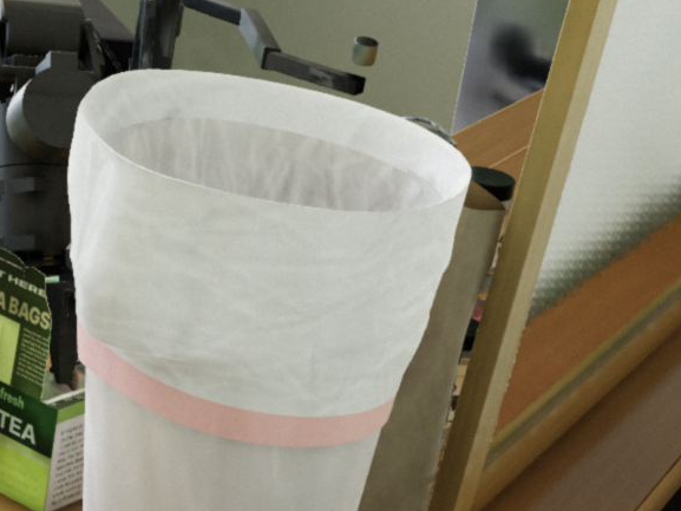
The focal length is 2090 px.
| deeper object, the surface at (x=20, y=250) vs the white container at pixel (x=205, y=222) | surface at (x=20, y=250) |
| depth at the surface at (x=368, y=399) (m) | 1.2 |
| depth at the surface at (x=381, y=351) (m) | 1.2 |
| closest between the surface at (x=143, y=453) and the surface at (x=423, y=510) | surface at (x=143, y=453) |
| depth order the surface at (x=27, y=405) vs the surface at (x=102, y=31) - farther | surface at (x=102, y=31) |
